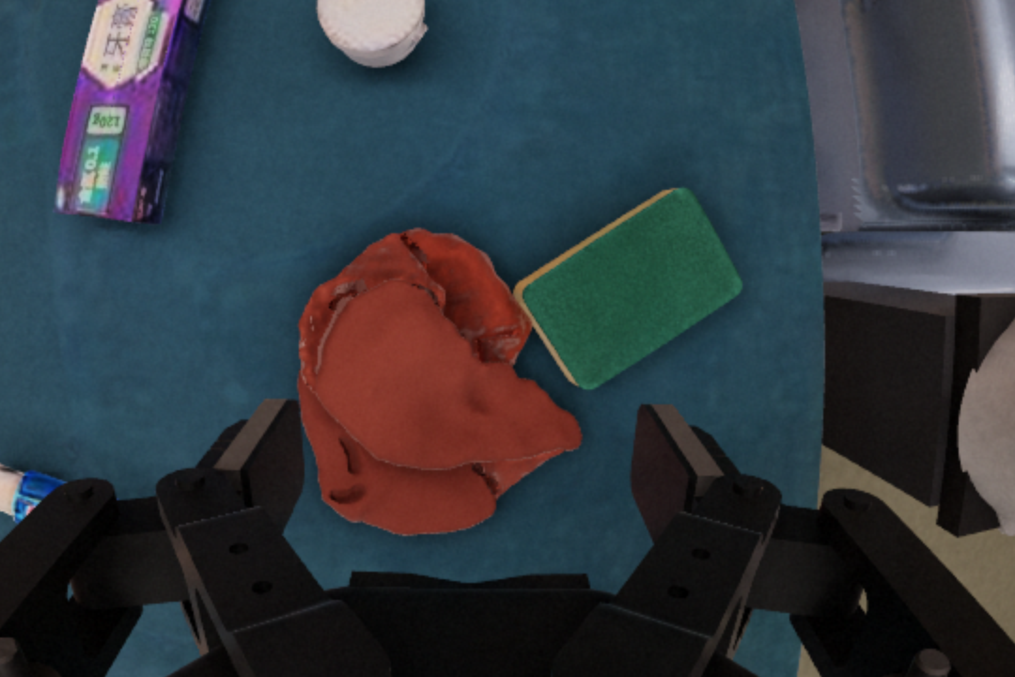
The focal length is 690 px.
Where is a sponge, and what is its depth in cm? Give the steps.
Location: (658, 239)
Edge pixels: (596, 233), (666, 342)
Apparent size = √((666 − 596)² + (342 − 233)²) = 130 px
Actual size ≈ 7.0 cm
Depth = focal length × actual size / apparent size = 690 × 7.0 / 130 = 37.2 cm
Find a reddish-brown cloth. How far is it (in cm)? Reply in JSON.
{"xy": [410, 354], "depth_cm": 35.0}
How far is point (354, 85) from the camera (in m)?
0.367
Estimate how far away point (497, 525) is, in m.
0.415
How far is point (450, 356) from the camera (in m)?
0.356
